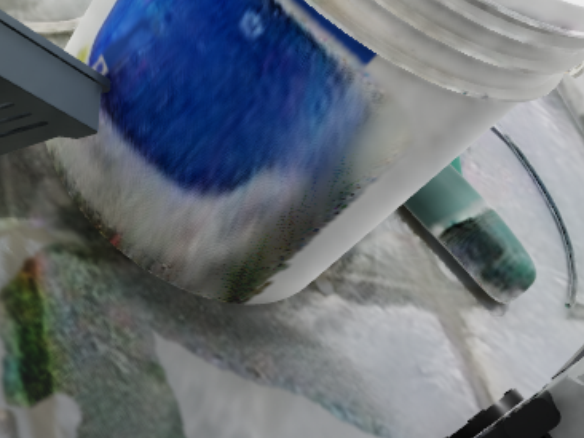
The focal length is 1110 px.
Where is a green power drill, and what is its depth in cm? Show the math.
Location: (503, 274)
Opposite edges: (453, 256), (500, 215)
Size in the image = sqrt((500 - 453)**2 + (256 - 215)**2) = 62 px
Physical size ~ 5.5 cm
Depth = focal length * physical size / size in the image = 1110 * 5.5 / 62 = 98.5 cm
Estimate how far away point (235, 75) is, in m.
0.678
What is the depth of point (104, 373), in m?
0.710
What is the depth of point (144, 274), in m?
0.787
